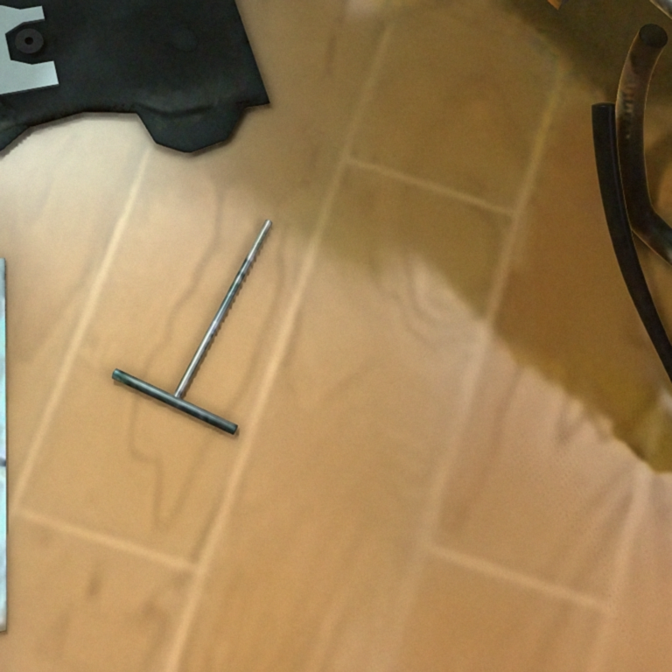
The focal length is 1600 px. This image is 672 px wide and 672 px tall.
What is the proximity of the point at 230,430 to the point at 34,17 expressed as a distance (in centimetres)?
37.4

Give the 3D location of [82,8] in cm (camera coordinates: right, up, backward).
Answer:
(-20.5, 26.5, -129.7)

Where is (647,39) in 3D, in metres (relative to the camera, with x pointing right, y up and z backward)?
(0.221, 0.211, -1.141)

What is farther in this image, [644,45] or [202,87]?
[202,87]

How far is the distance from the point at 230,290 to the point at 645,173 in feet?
1.102

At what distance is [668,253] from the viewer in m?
1.271

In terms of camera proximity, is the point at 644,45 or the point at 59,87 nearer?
the point at 644,45

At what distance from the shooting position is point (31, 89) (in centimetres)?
126.8

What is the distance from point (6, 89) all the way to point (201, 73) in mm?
155

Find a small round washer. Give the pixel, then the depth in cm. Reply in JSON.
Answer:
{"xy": [30, 51], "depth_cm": 127.3}

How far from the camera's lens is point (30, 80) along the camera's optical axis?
1.268 meters

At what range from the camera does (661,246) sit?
1.272m

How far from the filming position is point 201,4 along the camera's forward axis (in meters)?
1.308

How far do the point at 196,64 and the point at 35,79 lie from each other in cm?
12.8

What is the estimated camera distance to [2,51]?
1274mm

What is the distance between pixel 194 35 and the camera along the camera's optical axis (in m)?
1.299

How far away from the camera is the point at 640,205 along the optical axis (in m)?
1.265
